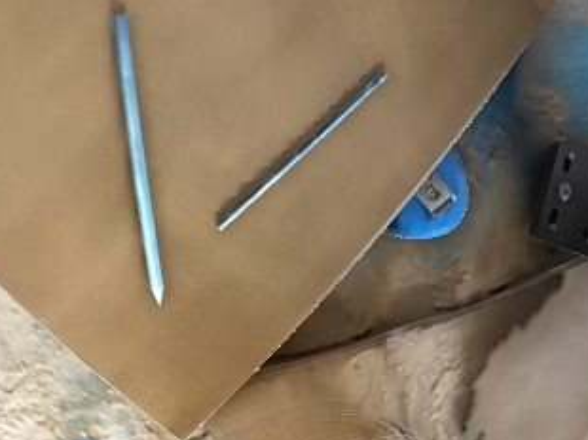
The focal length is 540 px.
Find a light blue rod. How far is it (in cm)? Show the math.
Location: (122, 27)
Edge pixels: (118, 13), (159, 306)
Apparent size = sqrt((159 - 118)^2 + (306 - 13)^2) = 296 px
True size: about 15.6 cm
Distance from the camera = focal length * true size / apparent size = 540 * 15.6 / 296 = 28.5 cm
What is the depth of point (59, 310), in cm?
28.1
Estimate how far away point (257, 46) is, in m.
0.274
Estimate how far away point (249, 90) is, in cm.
27.5
